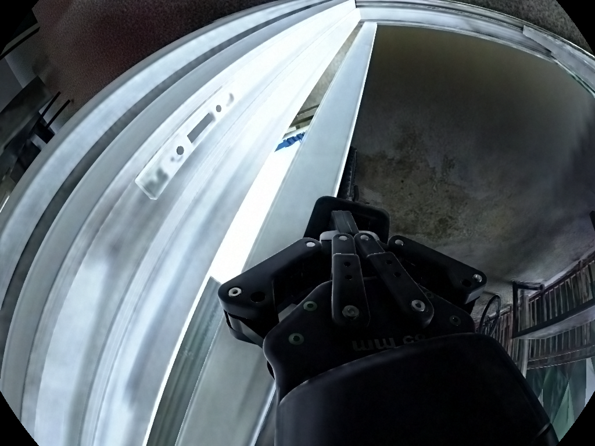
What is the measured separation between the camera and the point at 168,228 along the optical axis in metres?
0.134

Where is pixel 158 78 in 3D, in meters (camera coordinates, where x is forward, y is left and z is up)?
(0.135, 0.107, 0.112)

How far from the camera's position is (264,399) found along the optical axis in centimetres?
11.4

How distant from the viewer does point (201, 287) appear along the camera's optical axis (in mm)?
182

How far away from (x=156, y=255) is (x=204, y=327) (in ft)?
2.792

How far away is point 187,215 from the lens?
0.140 metres

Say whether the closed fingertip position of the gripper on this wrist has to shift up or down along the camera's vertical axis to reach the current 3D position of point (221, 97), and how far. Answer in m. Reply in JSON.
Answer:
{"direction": "up", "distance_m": 0.098}

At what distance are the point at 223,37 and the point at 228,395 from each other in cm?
31.1

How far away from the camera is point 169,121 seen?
11.1 centimetres

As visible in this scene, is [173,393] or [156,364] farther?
[173,393]

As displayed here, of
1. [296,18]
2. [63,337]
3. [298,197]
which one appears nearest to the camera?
[63,337]

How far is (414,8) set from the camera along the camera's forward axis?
0.535 meters

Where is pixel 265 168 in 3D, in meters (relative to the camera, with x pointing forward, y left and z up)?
(1.076, 0.148, 0.254)

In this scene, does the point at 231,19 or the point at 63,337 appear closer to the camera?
the point at 63,337

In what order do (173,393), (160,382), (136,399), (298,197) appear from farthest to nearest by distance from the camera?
(173,393) → (298,197) → (160,382) → (136,399)

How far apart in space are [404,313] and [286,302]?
0.059 meters

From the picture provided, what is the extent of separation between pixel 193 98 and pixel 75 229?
3.99 inches

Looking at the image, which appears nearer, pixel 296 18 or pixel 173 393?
pixel 296 18

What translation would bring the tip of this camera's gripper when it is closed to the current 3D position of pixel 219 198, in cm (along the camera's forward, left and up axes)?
(-0.4, 8.9, 1.8)

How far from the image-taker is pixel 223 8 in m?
0.732

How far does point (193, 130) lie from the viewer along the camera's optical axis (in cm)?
14.1

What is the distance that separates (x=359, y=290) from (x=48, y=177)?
172 mm

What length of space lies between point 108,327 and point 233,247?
0.837m

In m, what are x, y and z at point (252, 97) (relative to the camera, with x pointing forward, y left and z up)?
(0.206, 0.044, 0.123)

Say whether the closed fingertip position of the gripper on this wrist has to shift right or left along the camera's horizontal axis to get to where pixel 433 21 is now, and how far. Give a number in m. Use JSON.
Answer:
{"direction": "right", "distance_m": 0.486}

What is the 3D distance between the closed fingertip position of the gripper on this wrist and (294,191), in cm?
5.3

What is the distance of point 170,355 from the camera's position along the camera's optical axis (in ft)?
0.425
